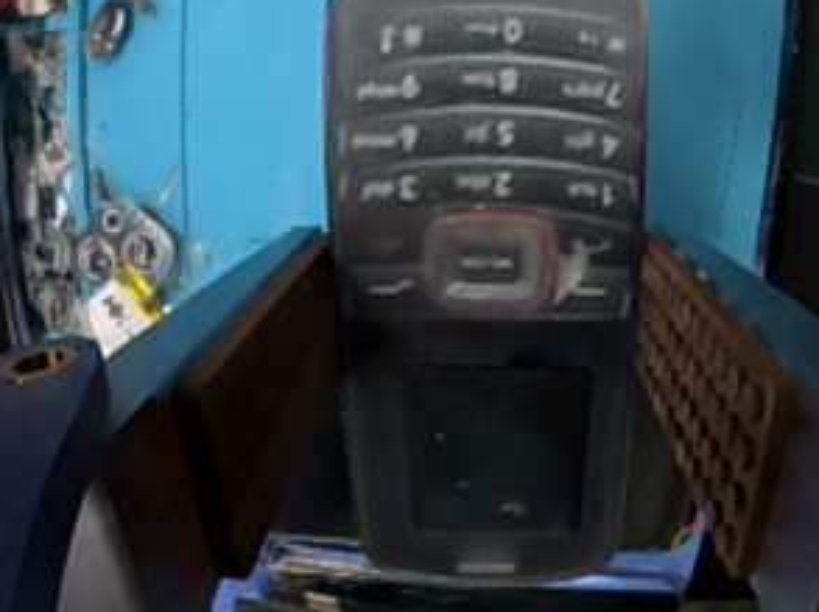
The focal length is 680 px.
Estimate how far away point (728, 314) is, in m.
0.063
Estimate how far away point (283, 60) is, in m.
0.174
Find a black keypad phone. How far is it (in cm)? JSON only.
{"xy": [482, 169], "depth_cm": 8.6}
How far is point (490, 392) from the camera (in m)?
0.098
